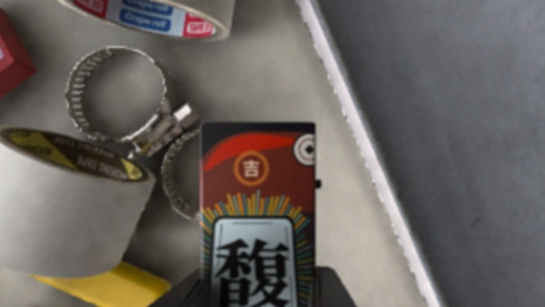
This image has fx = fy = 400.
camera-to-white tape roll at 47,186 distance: 4.5 inches
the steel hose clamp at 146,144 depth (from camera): 6.0 inches
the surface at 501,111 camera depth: 6.1 inches
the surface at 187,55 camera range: 6.2 inches
